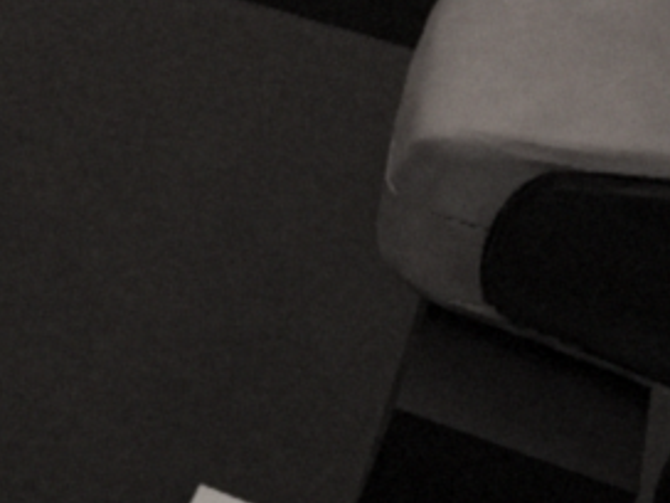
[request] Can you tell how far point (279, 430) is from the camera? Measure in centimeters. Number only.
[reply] 46.7
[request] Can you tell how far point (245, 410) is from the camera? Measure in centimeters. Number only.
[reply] 47.0
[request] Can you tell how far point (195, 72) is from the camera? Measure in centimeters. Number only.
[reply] 60.2
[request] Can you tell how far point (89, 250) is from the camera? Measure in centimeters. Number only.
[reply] 50.7
